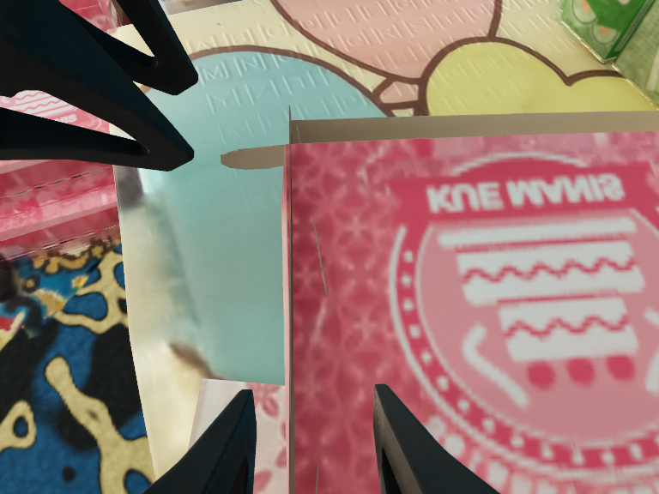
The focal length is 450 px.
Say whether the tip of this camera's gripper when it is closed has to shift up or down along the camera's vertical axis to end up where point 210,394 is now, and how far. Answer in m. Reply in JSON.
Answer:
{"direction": "down", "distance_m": 0.025}

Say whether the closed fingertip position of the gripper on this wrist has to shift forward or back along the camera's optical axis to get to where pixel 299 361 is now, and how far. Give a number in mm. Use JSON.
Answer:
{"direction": "forward", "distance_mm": 29}

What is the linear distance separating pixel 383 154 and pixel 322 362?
0.269 ft

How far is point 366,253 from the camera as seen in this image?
0.157m

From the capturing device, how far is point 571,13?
0.321m

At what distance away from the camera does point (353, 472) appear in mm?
130

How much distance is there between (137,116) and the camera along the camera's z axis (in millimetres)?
129

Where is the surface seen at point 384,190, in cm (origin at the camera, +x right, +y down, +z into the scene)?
(2.1, -2.1, 16.8)

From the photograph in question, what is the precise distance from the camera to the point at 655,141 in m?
0.179

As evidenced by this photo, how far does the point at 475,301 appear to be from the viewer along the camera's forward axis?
15.1cm

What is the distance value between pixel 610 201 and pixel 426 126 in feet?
0.251

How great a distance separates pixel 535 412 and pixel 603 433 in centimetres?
2.0

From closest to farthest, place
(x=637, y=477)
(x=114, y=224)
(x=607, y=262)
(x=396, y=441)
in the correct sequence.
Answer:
(x=396, y=441) < (x=637, y=477) < (x=607, y=262) < (x=114, y=224)

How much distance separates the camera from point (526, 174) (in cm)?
17.1

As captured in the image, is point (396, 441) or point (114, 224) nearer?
point (396, 441)

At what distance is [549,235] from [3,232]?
0.549 meters

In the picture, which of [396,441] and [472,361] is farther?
[472,361]

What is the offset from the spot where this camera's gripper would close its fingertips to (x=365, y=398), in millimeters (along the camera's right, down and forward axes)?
(15, 6, 24)

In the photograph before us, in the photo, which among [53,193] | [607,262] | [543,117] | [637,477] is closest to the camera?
[637,477]

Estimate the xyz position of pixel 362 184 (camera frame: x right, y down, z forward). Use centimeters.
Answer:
(1.2, -2.3, 16.8)

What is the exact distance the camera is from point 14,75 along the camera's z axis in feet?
0.317

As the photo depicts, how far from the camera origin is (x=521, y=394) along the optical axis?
0.139 metres

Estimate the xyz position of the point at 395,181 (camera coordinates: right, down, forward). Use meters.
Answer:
(0.025, -0.025, 0.169)

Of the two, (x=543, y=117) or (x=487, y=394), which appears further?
(x=543, y=117)

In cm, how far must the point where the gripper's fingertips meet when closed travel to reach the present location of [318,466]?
2.9

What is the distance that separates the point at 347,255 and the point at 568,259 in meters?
0.077

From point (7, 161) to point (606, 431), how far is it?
530 mm
